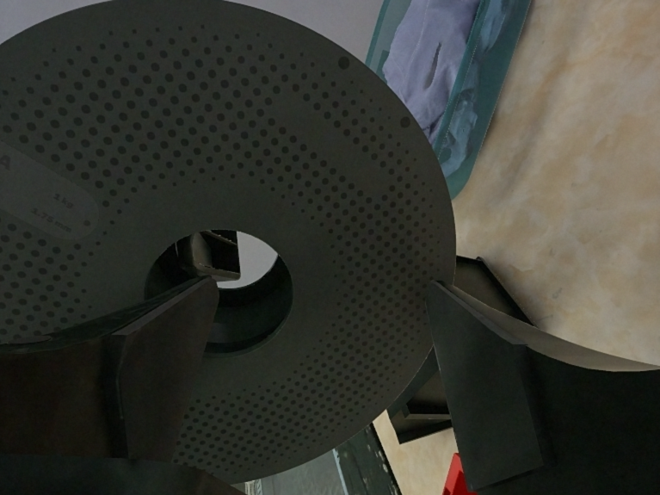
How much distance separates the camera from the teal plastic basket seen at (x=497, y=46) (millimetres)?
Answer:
389 mm.
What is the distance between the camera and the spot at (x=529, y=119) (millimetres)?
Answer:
381 mm.
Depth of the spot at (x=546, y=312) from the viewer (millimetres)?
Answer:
323 mm.
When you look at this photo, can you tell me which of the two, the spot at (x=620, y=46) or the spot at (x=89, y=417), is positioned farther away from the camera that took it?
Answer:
The spot at (x=620, y=46).
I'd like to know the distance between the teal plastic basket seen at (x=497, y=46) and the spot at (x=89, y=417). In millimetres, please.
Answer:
463 mm.
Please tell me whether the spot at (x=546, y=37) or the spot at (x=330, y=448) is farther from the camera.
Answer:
The spot at (x=546, y=37).
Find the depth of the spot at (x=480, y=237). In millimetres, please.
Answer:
410 mm.
